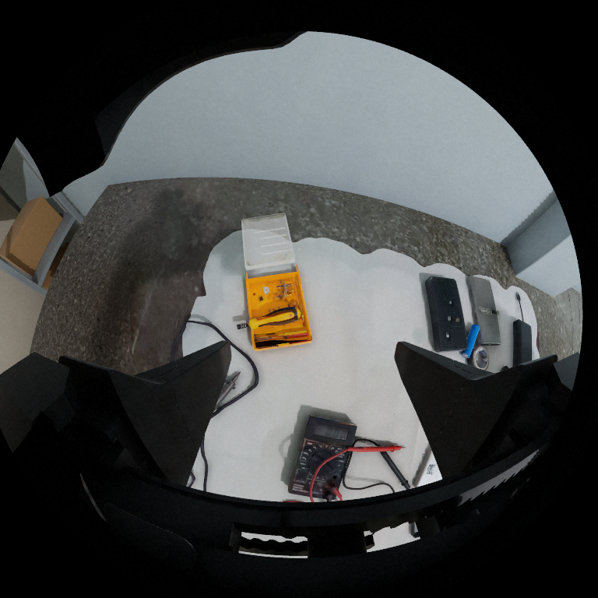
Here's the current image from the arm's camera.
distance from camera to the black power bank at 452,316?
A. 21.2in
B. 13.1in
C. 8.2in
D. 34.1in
B.
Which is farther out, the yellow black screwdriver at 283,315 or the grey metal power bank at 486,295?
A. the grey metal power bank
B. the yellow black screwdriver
A.
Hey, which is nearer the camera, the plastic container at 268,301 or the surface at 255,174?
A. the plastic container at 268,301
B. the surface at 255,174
A.
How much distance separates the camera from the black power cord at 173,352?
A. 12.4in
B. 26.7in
A.
